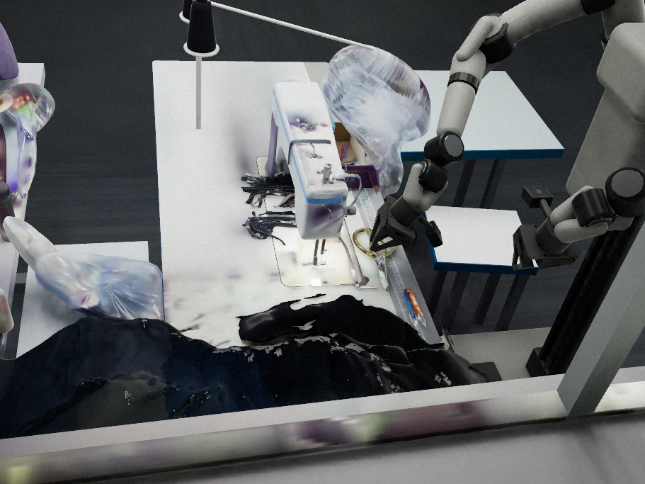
The depth of the yellow handled scissors near x=383, y=276 exceeds that of the rumpled dark cloth near x=124, y=369 by 41 centimeters.
The depth of point x=476, y=225 exceeds that of the white sewing machine near x=311, y=244 by 61 centimeters.
The depth of point x=221, y=167 exceeds that of the black garment near x=364, y=328 by 37 centimeters.
The distance from the yellow handled scissors near x=383, y=276 to the white sewing machine near x=311, y=244 is 18 centimeters.
The image puts point x=345, y=243 at a depth of 165 centimeters.
The 3D distance between the black garment near x=364, y=328 and the rumpled dark cloth near x=124, y=369 comes to 49 centimeters.
The estimated distance from point x=345, y=243 to point x=619, y=122 is 63 centimeters.
